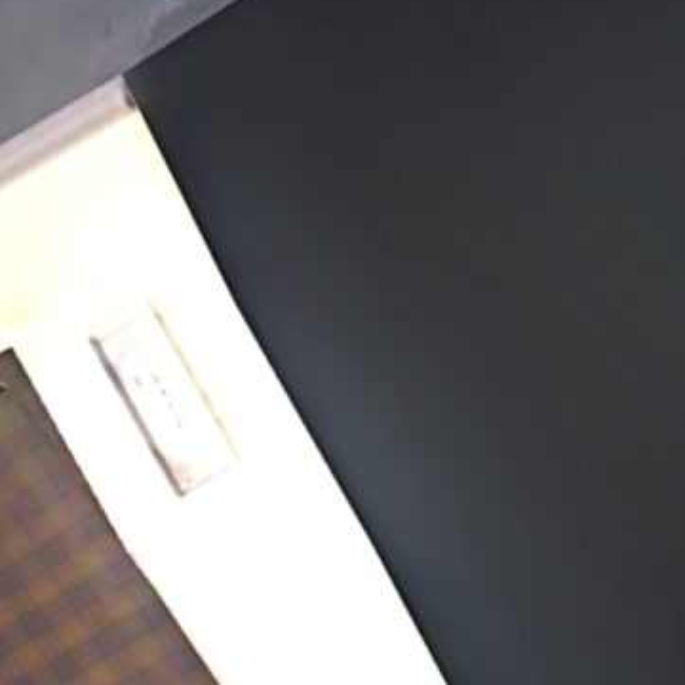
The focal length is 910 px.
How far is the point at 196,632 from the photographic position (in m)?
0.98

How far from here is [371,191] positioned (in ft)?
3.50

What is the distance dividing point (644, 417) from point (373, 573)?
0.34 metres

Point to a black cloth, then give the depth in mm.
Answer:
(619,236), 1060 mm

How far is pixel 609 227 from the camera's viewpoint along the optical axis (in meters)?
1.06

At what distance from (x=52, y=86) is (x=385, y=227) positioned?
3.895 ft

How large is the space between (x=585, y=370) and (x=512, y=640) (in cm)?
30.4

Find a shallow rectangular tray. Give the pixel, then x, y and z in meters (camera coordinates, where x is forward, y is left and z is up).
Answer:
(126, 354), at (1.038, 0.252, -0.015)

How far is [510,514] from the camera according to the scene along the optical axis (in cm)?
99.5

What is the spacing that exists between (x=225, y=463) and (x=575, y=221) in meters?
0.47

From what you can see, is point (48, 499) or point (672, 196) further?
point (672, 196)

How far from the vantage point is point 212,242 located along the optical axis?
1054mm

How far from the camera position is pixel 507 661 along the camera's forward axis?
3.157 ft

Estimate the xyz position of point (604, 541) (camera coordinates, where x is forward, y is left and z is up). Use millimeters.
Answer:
(990, -278, -216)

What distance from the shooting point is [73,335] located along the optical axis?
1.04 metres

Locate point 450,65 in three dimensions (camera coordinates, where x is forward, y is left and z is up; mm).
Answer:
(1100, -118, 312)

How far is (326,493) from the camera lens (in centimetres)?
101.1
